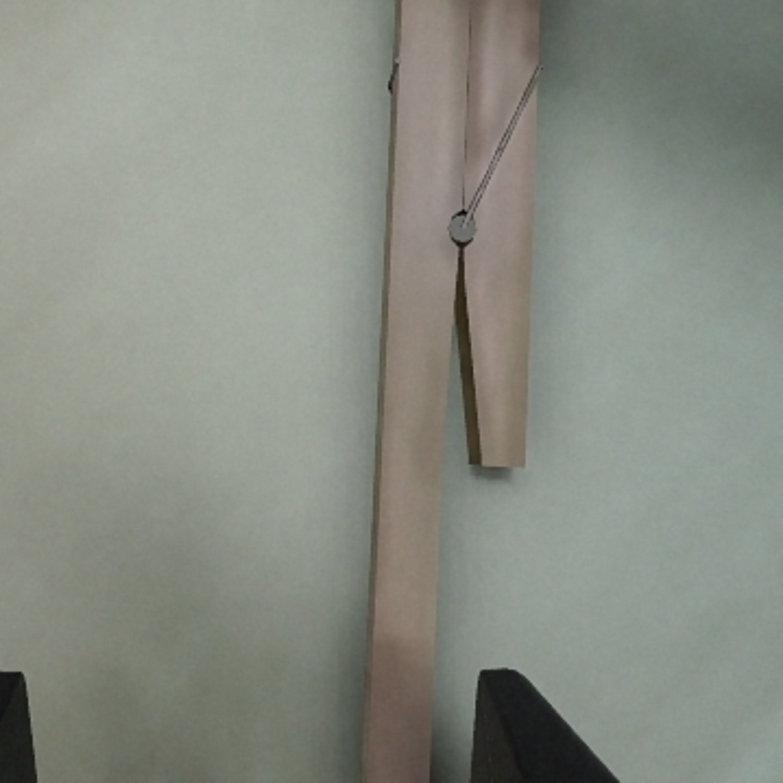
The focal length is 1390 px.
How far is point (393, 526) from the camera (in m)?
0.168
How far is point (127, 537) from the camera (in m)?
0.181
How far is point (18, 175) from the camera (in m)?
0.188
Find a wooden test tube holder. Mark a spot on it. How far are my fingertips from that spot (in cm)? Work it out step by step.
Where the fingertips would meet: at (252, 732), depth ≈ 10.8 cm
Wooden test tube holder: at (450, 94), depth ≈ 17.5 cm
Forward = object depth − fingertip depth = 17.5 − 10.8 = 6.7 cm
Right of the fingertips ≈ 2.5 cm
Down from the fingertips ≈ -5.7 cm
Total distance = √(forward² + right² + down²) = √(6.7² + 2.5² + (-5.7)²) = 9.1 cm
